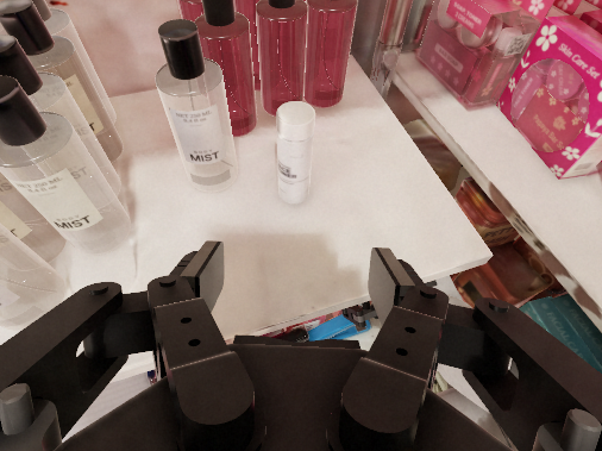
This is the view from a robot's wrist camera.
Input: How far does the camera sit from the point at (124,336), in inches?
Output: 4.1 inches
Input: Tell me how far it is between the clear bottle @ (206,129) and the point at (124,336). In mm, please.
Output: 222 millimetres
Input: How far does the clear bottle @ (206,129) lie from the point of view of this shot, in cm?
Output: 29.2 centimetres
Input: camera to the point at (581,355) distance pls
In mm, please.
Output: 458 millimetres
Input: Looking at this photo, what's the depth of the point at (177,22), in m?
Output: 0.249 metres
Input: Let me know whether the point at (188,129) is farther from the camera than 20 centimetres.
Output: yes
